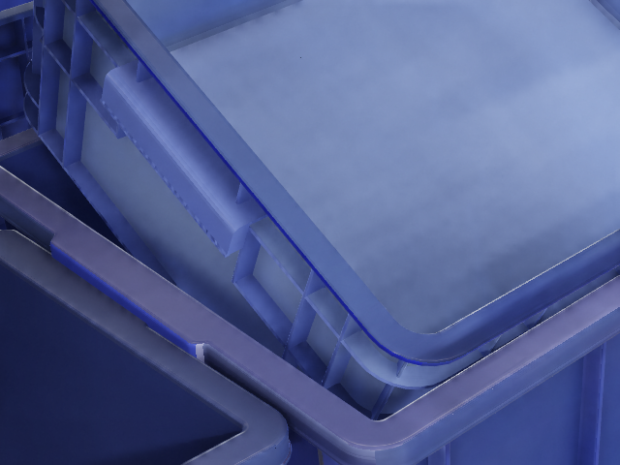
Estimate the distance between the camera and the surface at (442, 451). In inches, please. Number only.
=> 24.6
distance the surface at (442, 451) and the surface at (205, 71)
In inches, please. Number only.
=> 13.9
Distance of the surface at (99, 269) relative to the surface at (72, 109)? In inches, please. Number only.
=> 4.4
